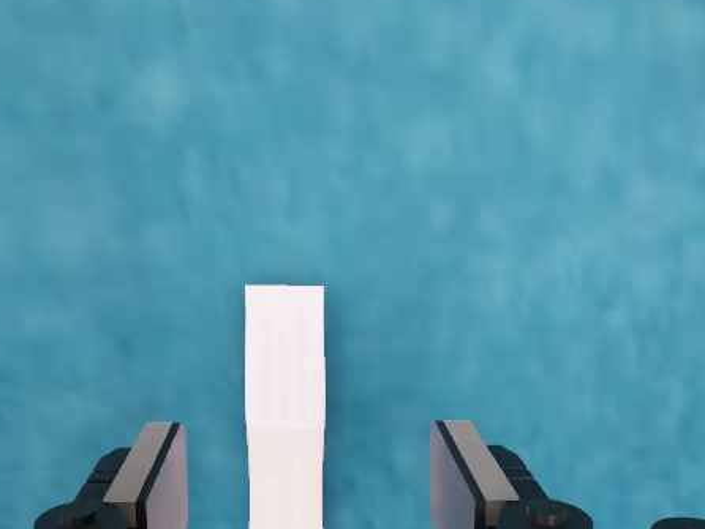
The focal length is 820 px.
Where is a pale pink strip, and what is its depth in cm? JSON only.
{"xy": [299, 341], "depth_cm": 18.1}
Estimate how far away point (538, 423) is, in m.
0.190
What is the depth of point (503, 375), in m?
0.188
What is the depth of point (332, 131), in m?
0.174
